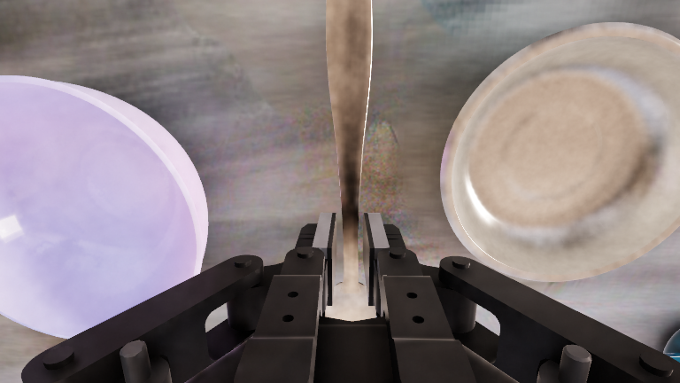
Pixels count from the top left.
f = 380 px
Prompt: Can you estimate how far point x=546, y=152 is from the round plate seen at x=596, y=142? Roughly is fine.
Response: roughly 3 cm

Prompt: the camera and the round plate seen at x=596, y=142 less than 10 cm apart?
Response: no

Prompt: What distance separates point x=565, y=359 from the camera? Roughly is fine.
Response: roughly 8 cm

